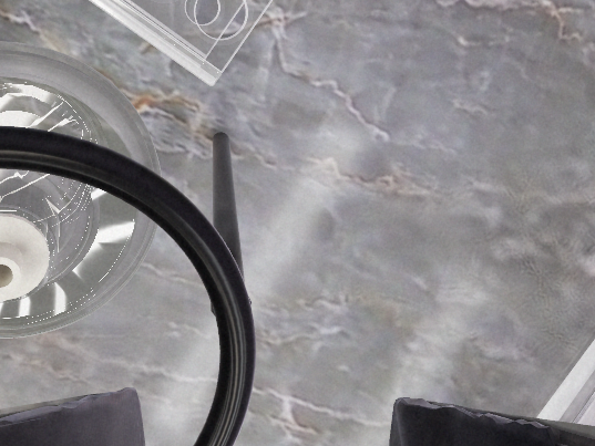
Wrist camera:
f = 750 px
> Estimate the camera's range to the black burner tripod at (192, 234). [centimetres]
11.8 centimetres.
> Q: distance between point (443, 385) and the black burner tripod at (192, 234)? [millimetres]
215 millimetres.
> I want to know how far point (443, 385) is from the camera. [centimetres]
30.9 centimetres.
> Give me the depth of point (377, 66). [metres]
0.256 metres.
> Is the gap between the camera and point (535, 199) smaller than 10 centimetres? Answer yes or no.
No.
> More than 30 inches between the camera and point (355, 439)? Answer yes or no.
No.
